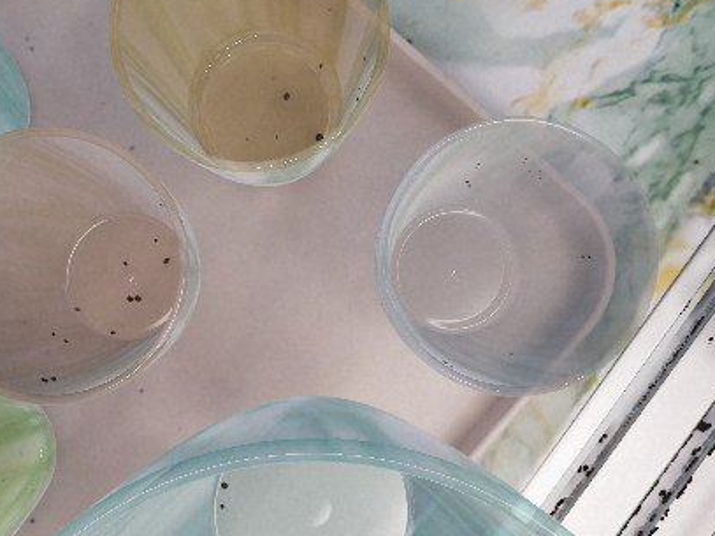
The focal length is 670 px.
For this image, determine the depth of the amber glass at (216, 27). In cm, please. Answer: About 23.5 cm.
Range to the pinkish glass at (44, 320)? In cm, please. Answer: About 22.2 cm.
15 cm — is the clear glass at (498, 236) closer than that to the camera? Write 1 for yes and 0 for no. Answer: 0
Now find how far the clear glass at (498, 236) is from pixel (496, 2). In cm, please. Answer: About 9.0 cm.
